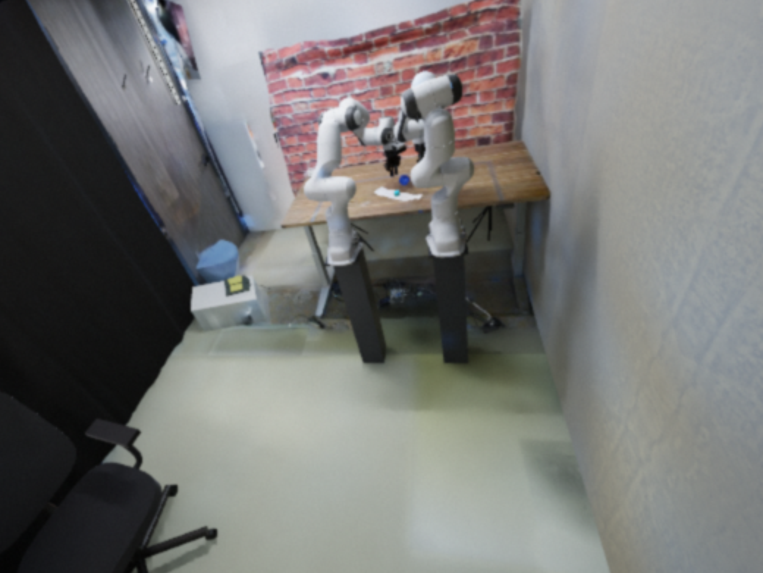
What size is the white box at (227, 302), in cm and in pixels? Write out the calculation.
Physical span ≈ 56.1 cm
Opposite edges: (190, 309), (262, 296)
Apparent span = √((262 - 190)² + (309 - 296)²) = 73 px
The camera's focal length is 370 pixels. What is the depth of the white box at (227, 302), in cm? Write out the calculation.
Depth = focal length · physical span / apparent span = 370 · 56.1 / 73 = 284.3 cm
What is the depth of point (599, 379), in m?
1.355
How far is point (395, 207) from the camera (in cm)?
209.5
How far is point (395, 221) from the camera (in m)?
3.629
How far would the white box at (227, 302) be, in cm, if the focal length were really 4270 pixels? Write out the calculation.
Depth = focal length · physical span / apparent span = 4270 · 56.1 / 73 = 3281.5 cm
